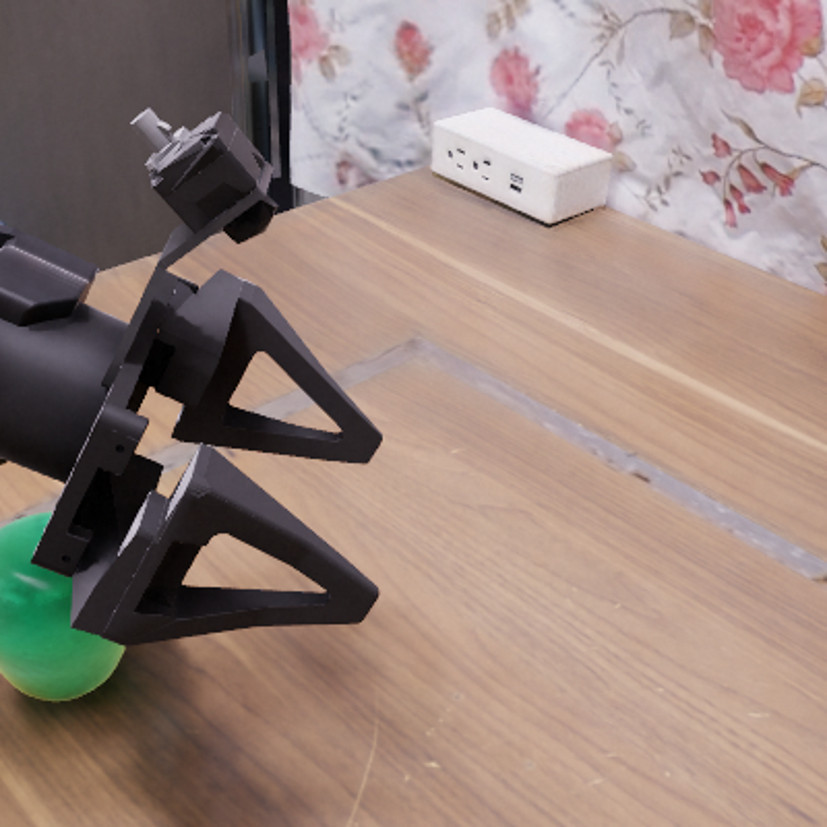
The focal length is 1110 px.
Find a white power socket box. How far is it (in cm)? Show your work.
Pixel: (567, 191)
Opposite edges: (432, 133), (605, 200)
Span in pixels = sqrt((605 - 432)^2 + (200 - 133)^2) = 186 px
True span ≈ 15.7 cm
Distance from the camera = focal length * true span / span in pixels = 1110 * 15.7 / 186 = 93.7 cm
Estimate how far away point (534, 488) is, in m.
0.60
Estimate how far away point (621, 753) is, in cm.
46.1
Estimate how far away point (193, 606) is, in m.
0.34
